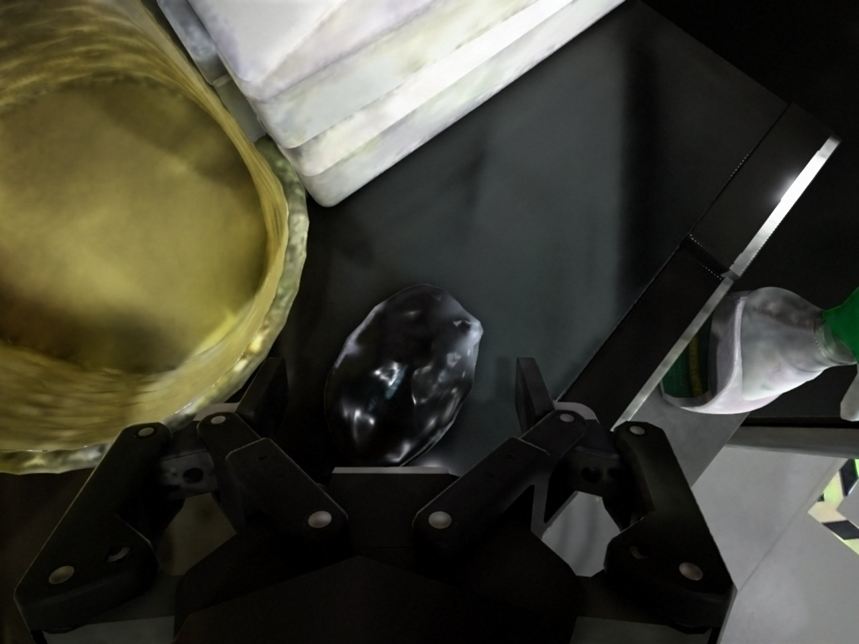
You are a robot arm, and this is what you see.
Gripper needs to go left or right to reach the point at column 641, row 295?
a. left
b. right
b.
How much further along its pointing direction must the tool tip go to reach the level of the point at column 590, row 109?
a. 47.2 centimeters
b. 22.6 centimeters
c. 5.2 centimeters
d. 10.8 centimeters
d.
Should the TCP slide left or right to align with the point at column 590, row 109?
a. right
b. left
a.
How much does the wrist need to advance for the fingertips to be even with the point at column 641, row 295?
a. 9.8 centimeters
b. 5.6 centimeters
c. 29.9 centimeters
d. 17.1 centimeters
b.
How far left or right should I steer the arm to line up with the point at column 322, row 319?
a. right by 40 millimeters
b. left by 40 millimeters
b.
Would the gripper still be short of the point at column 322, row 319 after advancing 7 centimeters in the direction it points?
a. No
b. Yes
a.
